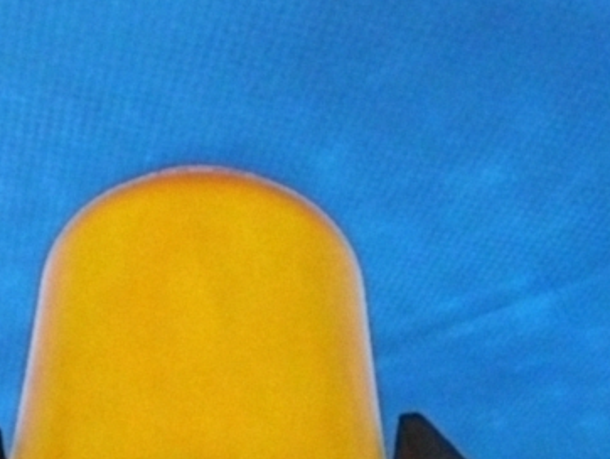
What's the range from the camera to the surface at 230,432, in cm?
11.9
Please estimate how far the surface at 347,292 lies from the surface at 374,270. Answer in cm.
9.4
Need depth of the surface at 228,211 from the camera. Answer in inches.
5.7
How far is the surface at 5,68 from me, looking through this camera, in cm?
19.6
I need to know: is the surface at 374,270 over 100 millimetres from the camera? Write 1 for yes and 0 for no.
1
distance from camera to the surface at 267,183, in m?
0.152
